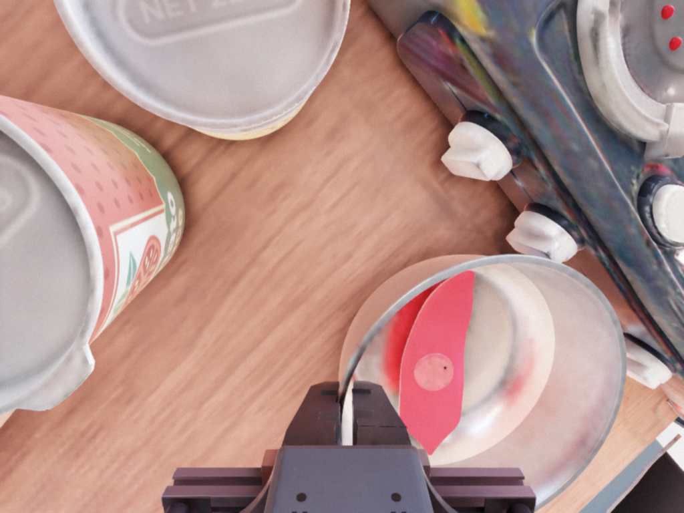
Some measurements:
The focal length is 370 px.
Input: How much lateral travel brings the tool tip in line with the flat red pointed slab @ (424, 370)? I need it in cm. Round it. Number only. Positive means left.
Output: -4
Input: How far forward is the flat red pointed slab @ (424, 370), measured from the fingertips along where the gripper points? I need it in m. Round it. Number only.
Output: 0.02
